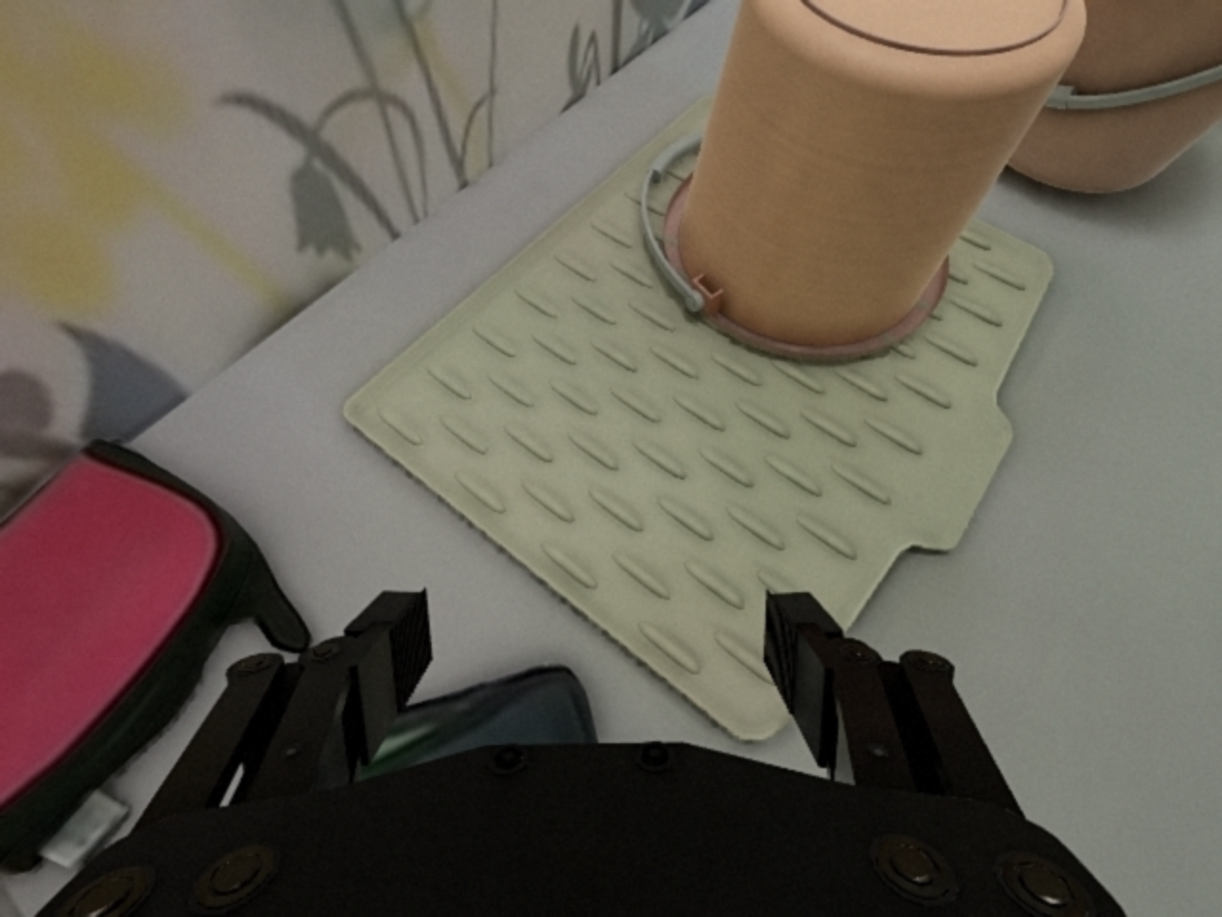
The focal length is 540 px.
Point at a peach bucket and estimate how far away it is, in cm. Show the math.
Pixel: (837, 245)
Edges: (722, 66), (978, 208)
Span in the image = sqrt((978 - 722)^2 + (208 - 66)^2) = 293 px
Real span: about 14.7 cm
Depth = focal length * real span / span in the image = 540 * 14.7 / 293 = 27.1 cm
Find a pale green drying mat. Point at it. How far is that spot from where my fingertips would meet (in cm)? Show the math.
Where the fingertips would meet: at (597, 617), depth: about 11.8 cm
Pale green drying mat: at (625, 402), depth: about 32.7 cm
Ahead = object depth - fingertip depth = 32.7 - 11.8 = 20.9 cm
Right of the fingertips: about 1.2 cm
Down from the fingertips: about -6.9 cm
Straight-line distance = sqrt(ahead^2 + right^2 + down^2) = sqrt(20.9^2 + 1.2^2 + (-6.9)^2) = 22.0 cm
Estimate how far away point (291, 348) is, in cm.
34.8
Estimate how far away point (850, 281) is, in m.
0.296
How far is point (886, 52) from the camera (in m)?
0.213
